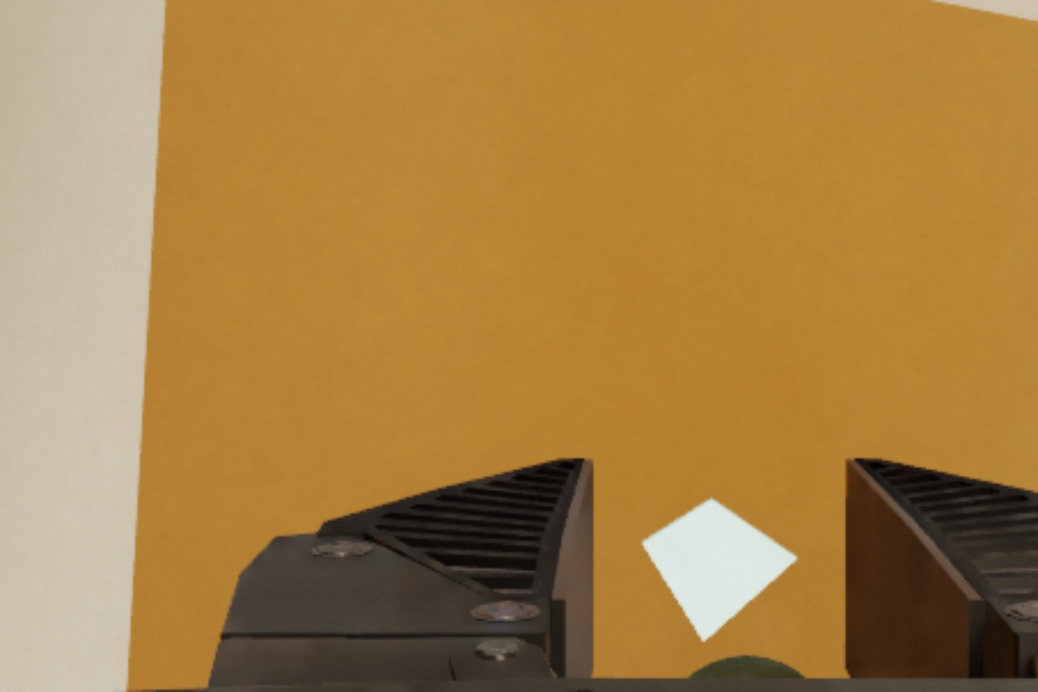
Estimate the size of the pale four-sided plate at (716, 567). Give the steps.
Real size ≈ 1.5 cm
Edge pixels: (678, 518), (751, 600)
Apparent size = √((751 − 678)² + (600 − 518)²) = 110 px
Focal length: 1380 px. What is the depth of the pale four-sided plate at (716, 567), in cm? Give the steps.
Depth = focal length × real size / apparent size = 1380 × 1.5 / 110 = 18.8 cm
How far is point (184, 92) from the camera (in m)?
0.188
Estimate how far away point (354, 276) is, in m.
0.189
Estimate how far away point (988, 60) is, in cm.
18.8
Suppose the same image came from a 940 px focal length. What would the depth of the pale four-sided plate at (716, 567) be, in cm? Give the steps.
Depth = focal length × real size / apparent size = 940 × 1.5 / 110 = 12.8 cm
